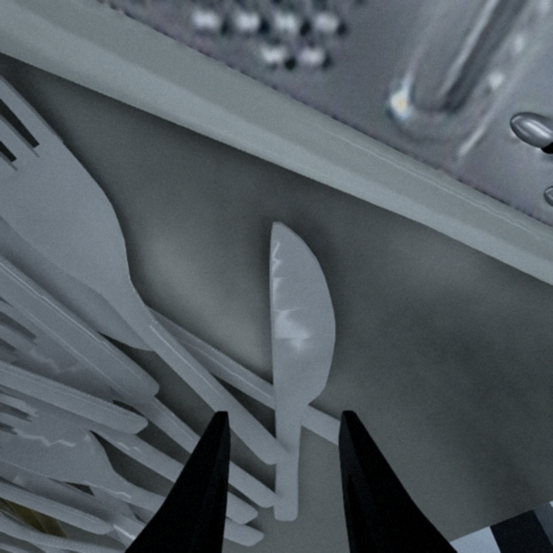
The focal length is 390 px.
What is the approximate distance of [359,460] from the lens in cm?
8.5

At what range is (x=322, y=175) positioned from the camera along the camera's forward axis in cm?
7.8

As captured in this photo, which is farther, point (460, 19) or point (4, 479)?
point (4, 479)

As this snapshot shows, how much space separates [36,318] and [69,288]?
0.040ft

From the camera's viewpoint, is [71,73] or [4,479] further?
[4,479]

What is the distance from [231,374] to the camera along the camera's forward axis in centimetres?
13.0

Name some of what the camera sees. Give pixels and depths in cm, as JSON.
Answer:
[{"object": "white knife", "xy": [302, 351], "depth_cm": 12.2}, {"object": "white fork", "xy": [132, 390], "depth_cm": 13.0}]

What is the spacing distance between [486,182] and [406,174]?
0.71 inches

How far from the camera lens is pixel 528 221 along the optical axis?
84 mm

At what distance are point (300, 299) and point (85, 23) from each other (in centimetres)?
7.7

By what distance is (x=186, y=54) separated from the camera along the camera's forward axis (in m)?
0.07

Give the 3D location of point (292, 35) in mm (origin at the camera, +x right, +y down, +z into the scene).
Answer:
(3, -41, 66)

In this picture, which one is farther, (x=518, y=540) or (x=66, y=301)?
(x=518, y=540)

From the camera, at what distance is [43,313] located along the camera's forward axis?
0.11m

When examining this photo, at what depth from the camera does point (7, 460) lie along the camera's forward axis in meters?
0.13

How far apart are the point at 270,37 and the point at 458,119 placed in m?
0.04

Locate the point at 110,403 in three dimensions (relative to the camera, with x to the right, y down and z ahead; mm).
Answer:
(-53, 41, 123)

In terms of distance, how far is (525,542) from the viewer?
13.93 inches
